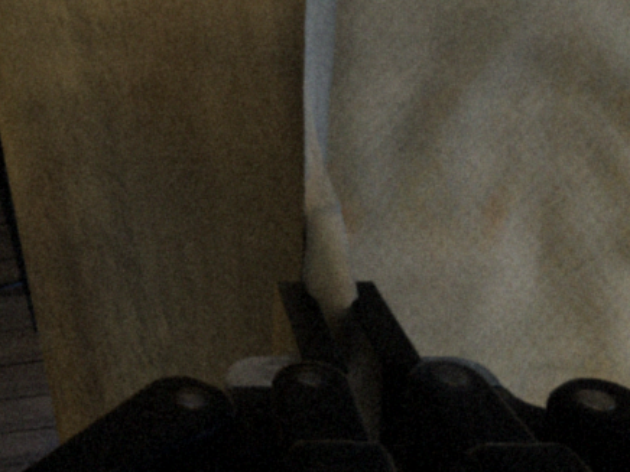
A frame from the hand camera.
The z-distance from the camera to point [187, 116] is 9.7 in.
From the viewpoint, point [272, 223] is farther than point [190, 380] by approximately 5.6 in.
Point [405, 192] is at a depth of 9.9 in.
Point [609, 201] sits 10.9 in from the camera.
The distance between the lens and point [172, 365] is 10.8 in.
Point [609, 201] and point [187, 116] are 5.4 in apart.
